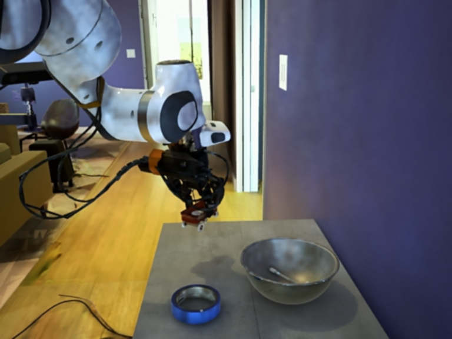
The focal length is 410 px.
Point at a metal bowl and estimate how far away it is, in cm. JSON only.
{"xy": [311, 258], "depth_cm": 88.9}
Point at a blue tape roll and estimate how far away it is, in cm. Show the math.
Position in the image: (206, 313)
Edge pixels: (171, 304), (220, 304)
Apparent size = 220 - 171 = 49 px
Real size ≈ 9.3 cm
Distance = focal length * real size / apparent size = 410 * 9.3 / 49 = 77.8 cm
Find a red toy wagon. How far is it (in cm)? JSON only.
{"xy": [185, 218], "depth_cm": 90.4}
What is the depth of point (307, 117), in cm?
123.5
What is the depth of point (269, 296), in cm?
77.1
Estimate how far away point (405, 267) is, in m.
0.671
